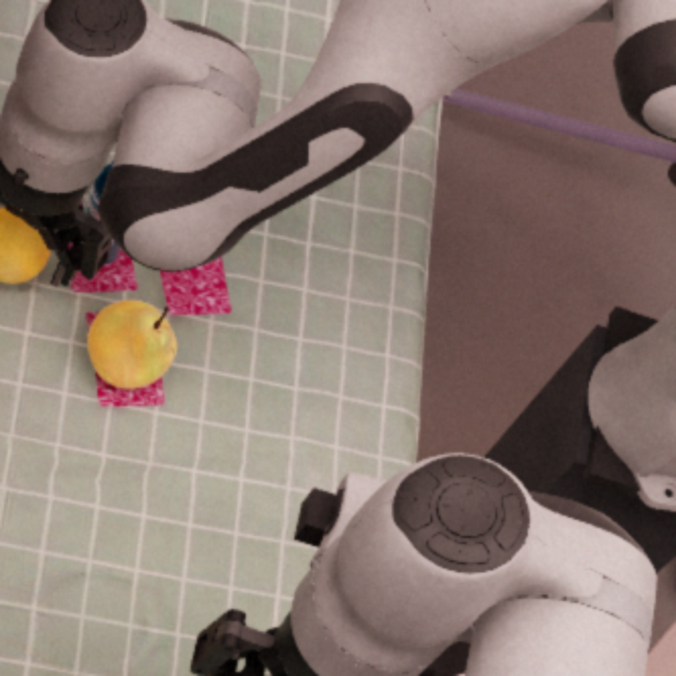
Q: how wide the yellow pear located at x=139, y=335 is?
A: Something like 0.07 m.
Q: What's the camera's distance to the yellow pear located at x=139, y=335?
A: Approximately 1.92 m.
